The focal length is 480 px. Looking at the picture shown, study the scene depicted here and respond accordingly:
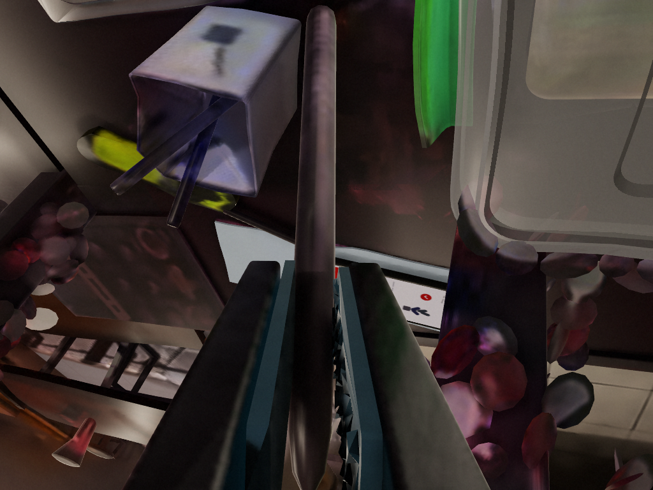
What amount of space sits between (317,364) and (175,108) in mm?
257

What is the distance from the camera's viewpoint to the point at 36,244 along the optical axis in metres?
0.465

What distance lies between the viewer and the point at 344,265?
481 mm

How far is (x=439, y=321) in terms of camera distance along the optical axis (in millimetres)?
507

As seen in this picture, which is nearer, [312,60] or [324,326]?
[324,326]

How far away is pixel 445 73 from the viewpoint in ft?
0.710

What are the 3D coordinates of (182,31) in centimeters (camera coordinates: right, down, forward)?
(-8.9, -13.1, 29.7)

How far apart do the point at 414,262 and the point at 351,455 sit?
0.425 m

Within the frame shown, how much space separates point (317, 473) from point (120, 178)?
0.252 m

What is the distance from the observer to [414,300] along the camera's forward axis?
491 mm

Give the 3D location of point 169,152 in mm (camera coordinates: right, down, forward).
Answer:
(-97, -57, 298)

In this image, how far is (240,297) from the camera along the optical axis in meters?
0.075

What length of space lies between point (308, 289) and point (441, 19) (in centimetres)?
15.1

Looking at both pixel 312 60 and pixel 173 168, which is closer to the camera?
pixel 312 60

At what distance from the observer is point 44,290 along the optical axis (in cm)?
50.9

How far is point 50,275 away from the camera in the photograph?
0.496 meters

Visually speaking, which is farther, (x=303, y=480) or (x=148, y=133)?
(x=148, y=133)
